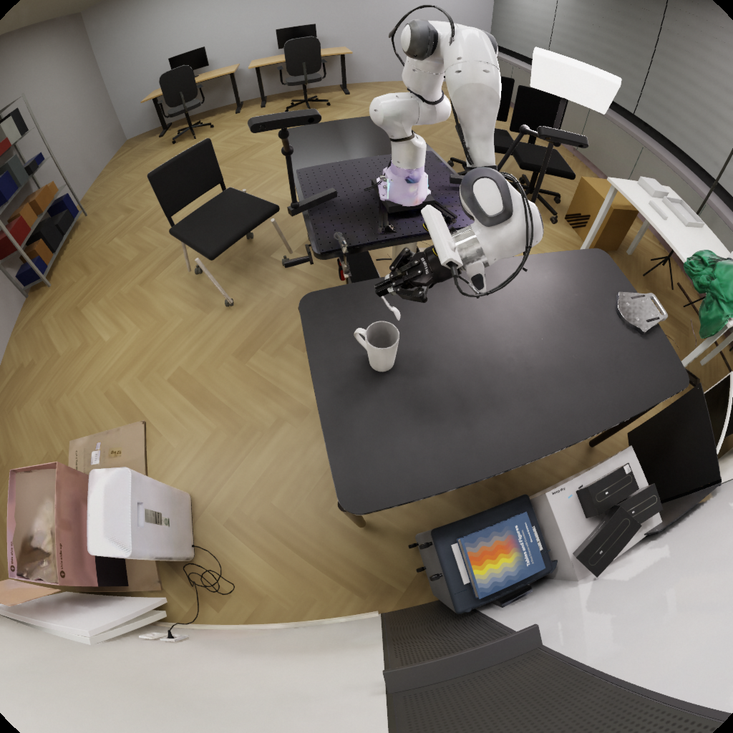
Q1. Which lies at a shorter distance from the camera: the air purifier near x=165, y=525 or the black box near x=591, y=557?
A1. the black box

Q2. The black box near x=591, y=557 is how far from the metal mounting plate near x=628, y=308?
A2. 34.2 inches

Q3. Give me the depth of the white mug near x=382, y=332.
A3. 35.5 inches

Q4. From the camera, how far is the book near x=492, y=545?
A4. 35.3 inches

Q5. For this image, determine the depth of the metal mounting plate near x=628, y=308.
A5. 40.1 inches

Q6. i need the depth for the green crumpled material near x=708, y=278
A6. 43.6 inches

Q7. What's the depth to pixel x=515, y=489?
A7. 57.6 inches

